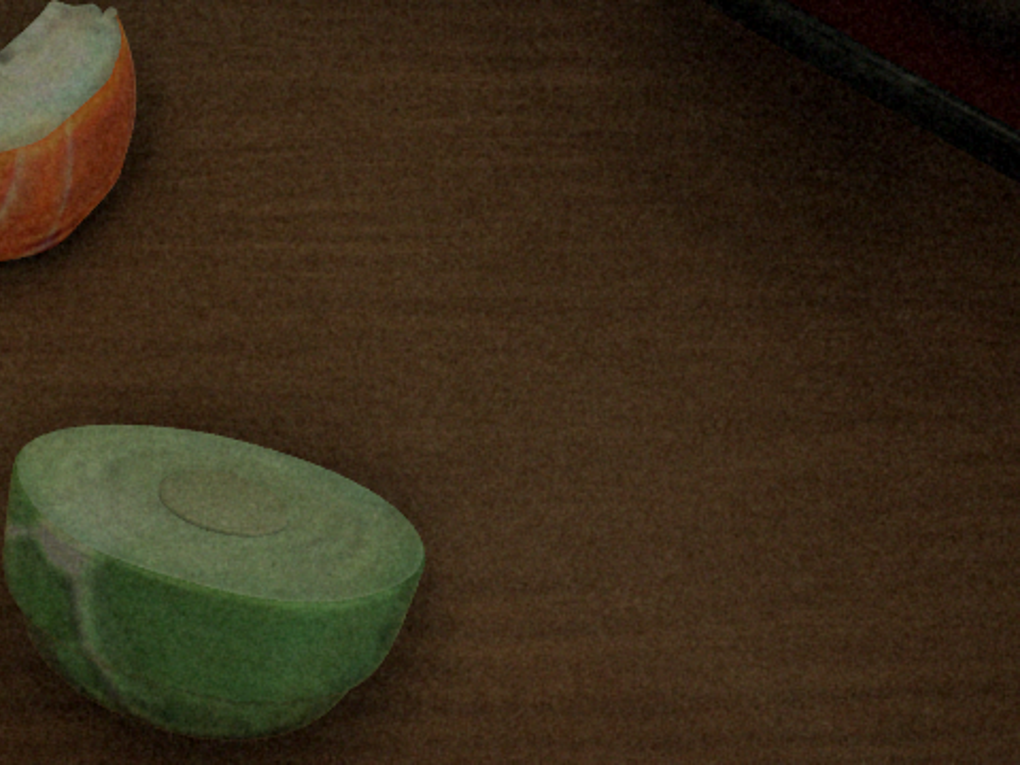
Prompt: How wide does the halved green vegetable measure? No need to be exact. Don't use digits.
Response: Six centimetres.

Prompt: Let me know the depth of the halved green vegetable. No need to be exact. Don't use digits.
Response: Nineteen centimetres.

